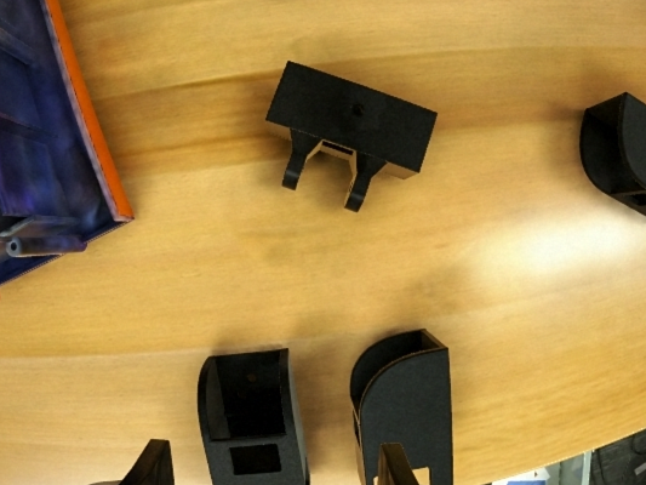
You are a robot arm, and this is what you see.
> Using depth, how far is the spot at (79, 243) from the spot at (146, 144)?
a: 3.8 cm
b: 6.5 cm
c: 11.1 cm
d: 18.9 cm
b
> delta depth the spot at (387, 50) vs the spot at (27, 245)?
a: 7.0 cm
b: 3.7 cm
a
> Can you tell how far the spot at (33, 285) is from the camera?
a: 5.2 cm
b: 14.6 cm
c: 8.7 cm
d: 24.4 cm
d
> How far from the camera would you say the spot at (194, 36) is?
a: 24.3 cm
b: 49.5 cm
a
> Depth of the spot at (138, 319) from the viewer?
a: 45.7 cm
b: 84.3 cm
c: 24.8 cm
c
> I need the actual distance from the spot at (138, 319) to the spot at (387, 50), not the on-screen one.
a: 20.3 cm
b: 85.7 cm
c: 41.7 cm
a
